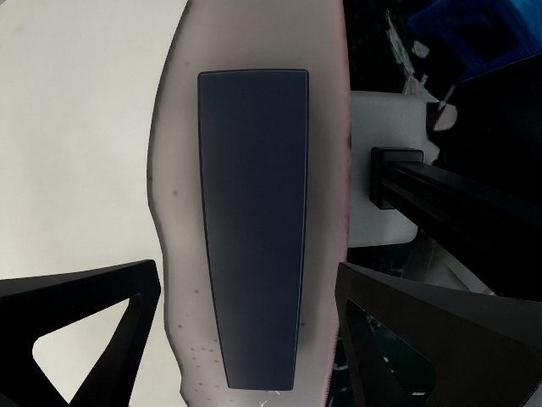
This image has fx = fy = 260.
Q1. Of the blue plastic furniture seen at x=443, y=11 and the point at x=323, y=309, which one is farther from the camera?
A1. the blue plastic furniture seen at x=443, y=11

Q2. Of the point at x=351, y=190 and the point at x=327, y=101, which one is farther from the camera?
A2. the point at x=351, y=190

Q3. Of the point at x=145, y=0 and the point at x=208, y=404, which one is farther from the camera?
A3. the point at x=208, y=404

